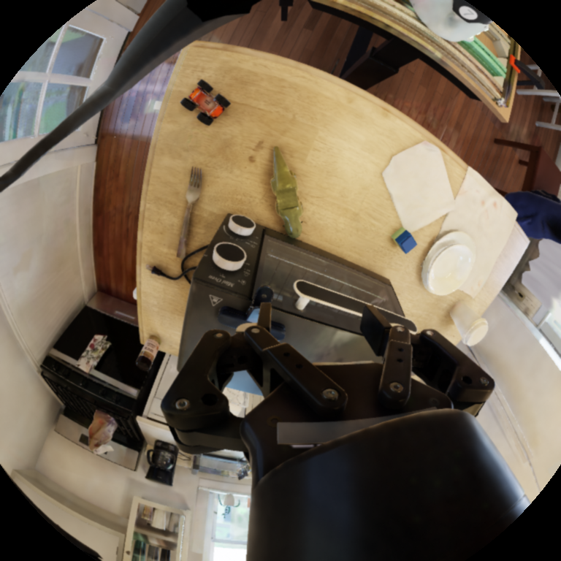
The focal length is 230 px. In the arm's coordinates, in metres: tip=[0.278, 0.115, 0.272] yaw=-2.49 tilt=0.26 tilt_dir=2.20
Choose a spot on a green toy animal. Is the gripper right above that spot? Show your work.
Green toy animal: pixel (285, 209)
Spot straight below the gripper: (296, 218)
Error right in the image: about -0.019 m
Error up in the image: about 0.017 m
Image right, in the arm's axes = (cos(yaw), sin(yaw)) = (cos(-2.49), sin(-2.49)) = (-0.795, -0.606)
Image up, in the arm's axes = (-sin(yaw), cos(yaw)) = (0.606, -0.795)
Move = error right * image right + error up * image up = -0.019 * (-0.795, -0.606) + 0.017 * (0.606, -0.795) = (0.025, -0.002) m
Target = tip + move = (0.278, 0.115) + (0.025, -0.002) = (0.303, 0.113) m
Distance to move = sqrt(0.025^2 + (-0.002)^2) = 0.025 m
Lined up (within 0.02 m)? 0.025 >= 0.02, so no
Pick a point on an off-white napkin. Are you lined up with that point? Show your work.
Off-white napkin: pixel (412, 168)
Spot straight below the gripper: (296, 218)
Error right in the image: about 0.221 m
Error up in the image: about 0.111 m
Image right, in the arm's axes = (cos(yaw), sin(yaw)) = (cos(-2.49), sin(-2.49)) = (-0.795, -0.606)
Image up, in the arm's axes = (-sin(yaw), cos(yaw)) = (0.606, -0.795)
Move = error right * image right + error up * image up = 0.221 * (-0.795, -0.606) + 0.111 * (0.606, -0.795) = (-0.108, -0.222) m
Target = tip + move = (0.278, 0.115) + (-0.108, -0.222) = (0.170, -0.107) m
Distance to move = sqrt((-0.108)^2 + (-0.222)^2) = 0.247 m
Lined up (within 0.02 m)? 0.247 >= 0.02, so no
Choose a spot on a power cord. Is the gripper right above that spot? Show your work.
Power cord: pixel (158, 273)
Spot straight below the gripper: (296, 218)
Error right in the image: about -0.289 m
Error up in the image: about -0.134 m
Image right, in the arm's axes = (cos(yaw), sin(yaw)) = (cos(-2.49), sin(-2.49)) = (-0.795, -0.606)
Image up, in the arm's axes = (-sin(yaw), cos(yaw)) = (0.606, -0.795)
Move = error right * image right + error up * image up = -0.289 * (-0.795, -0.606) + (-0.134) * (0.606, -0.795) = (0.149, 0.282) m
Target = tip + move = (0.278, 0.115) + (0.149, 0.282) = (0.427, 0.397) m
Distance to move = sqrt(0.149^2 + 0.282^2) = 0.319 m
Lined up (within 0.02 m)? 0.319 >= 0.02, so no
